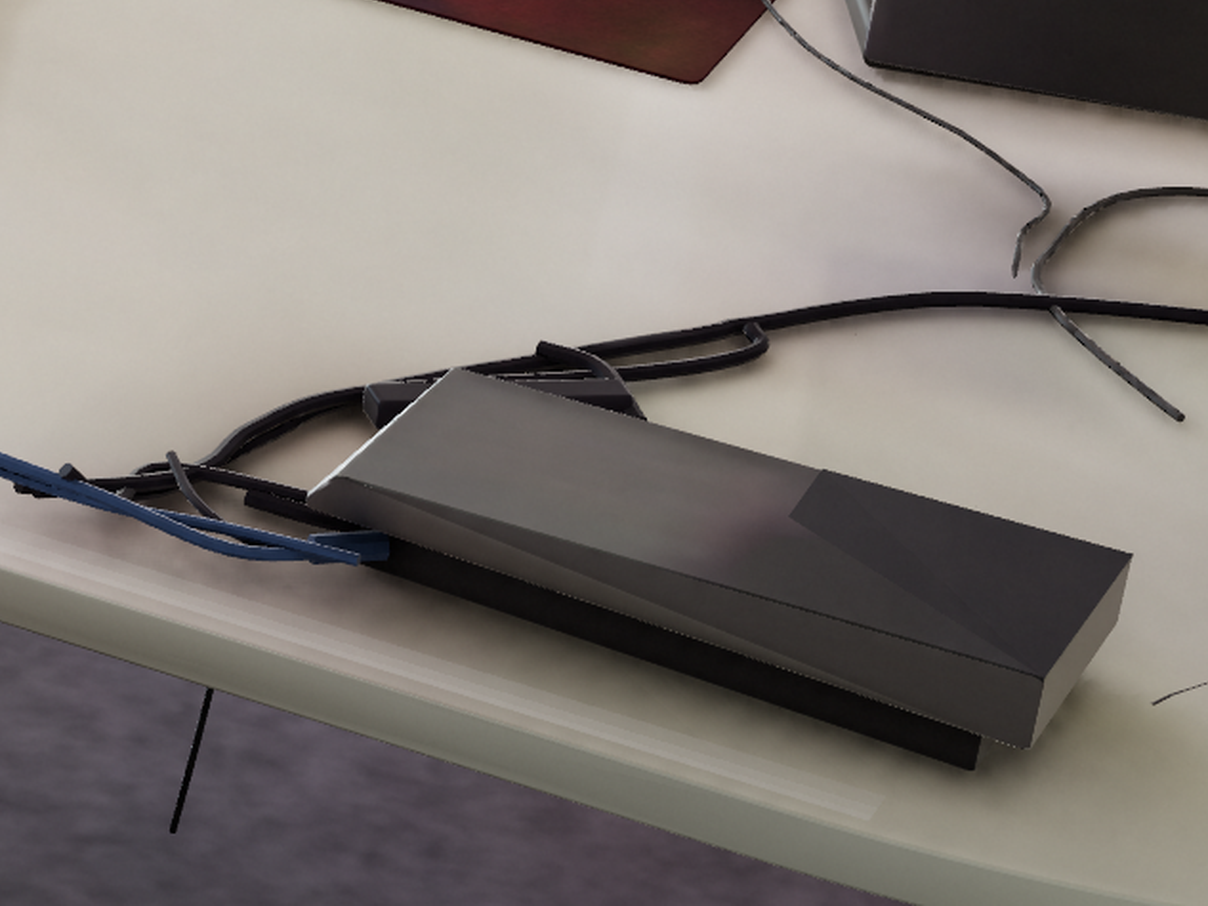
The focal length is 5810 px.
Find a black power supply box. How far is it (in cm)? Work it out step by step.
Position in the image: (970, 594)
Endpoints: (340, 466), (1083, 671)
Size in the image = √((1083 − 340)² + (671 − 466)²) = 771 px
True size ≈ 26.4 cm
Depth = focal length × true size ÷ size in the image = 5810 × 26.4 ÷ 771 = 198.9 cm
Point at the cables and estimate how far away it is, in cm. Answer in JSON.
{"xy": [105, 496], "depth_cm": 201.5}
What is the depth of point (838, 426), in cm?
219.9
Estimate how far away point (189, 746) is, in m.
3.413
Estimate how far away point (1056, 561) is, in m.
2.014
